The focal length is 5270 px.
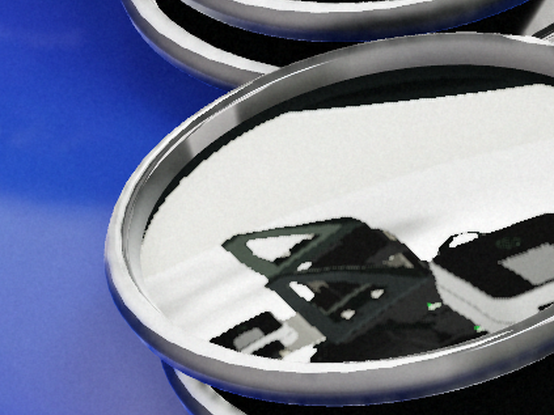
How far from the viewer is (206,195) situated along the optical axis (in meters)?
0.728

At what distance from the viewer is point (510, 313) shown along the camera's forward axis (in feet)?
2.273

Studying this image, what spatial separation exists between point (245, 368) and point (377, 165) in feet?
0.154

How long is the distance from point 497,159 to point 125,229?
52mm

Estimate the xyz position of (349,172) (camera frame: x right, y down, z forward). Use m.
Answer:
(0.010, -0.005, 0.724)

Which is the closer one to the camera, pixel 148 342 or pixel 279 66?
pixel 148 342

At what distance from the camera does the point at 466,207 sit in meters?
0.712

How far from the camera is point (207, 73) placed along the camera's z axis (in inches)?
30.70

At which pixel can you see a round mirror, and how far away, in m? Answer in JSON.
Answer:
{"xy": [390, 280], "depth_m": 0.702}

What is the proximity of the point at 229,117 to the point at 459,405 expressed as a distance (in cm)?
6.3

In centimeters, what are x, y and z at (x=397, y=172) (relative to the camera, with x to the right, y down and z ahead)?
(1.7, -0.5, 72.2)

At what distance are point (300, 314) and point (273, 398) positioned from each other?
15mm

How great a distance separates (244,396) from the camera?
694 mm

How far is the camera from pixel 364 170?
0.724m

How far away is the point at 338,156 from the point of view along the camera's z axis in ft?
2.390

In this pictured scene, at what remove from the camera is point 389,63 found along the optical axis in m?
0.747

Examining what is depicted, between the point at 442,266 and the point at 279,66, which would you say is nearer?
the point at 442,266
